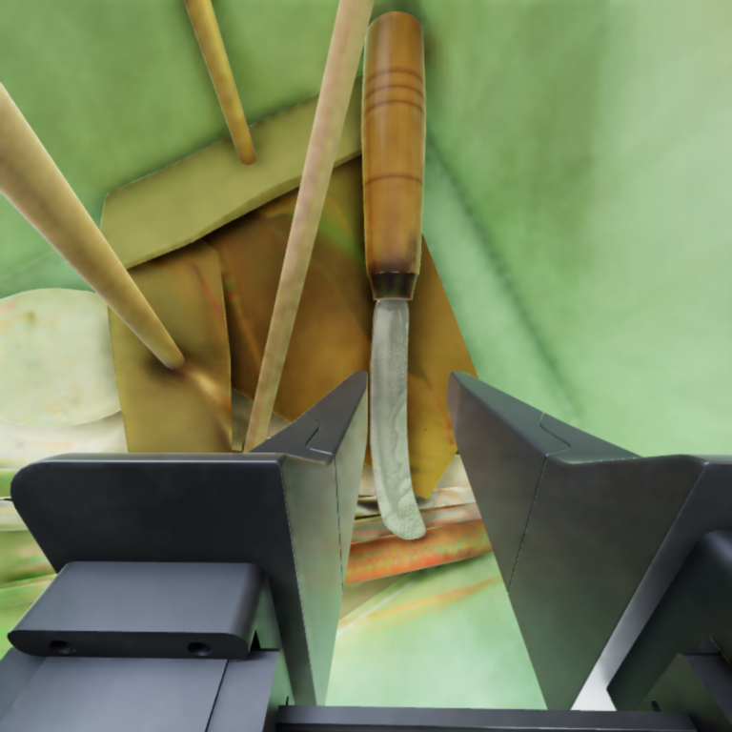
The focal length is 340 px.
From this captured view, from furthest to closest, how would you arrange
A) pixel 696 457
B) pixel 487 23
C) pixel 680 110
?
pixel 487 23, pixel 680 110, pixel 696 457

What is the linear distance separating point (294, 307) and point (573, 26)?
9.5 centimetres

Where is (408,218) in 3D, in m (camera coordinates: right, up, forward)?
(0.015, 0.052, 0.120)

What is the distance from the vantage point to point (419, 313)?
0.472 ft

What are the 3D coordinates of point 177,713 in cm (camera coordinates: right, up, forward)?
(-1.7, -3.2, 3.1)

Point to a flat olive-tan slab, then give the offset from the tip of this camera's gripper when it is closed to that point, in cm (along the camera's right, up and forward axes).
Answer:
(179,197), offset (-8.0, 6.7, 1.4)

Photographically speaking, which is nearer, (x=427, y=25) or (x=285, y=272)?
(x=285, y=272)

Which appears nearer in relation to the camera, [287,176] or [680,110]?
[680,110]

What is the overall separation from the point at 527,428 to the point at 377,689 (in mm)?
130

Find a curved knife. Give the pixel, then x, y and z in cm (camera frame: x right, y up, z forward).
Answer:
(403,177), at (1.3, 6.5, 11.7)

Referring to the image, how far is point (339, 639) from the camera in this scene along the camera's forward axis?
0.515ft

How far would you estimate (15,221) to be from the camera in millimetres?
111

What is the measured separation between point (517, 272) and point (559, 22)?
3.20 inches

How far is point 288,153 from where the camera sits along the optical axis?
0.422 ft

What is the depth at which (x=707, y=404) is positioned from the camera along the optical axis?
106mm

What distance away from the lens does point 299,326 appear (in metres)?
0.138

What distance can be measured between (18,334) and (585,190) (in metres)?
0.188

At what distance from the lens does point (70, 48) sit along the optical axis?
3.04 inches

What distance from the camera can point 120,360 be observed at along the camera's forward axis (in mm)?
112
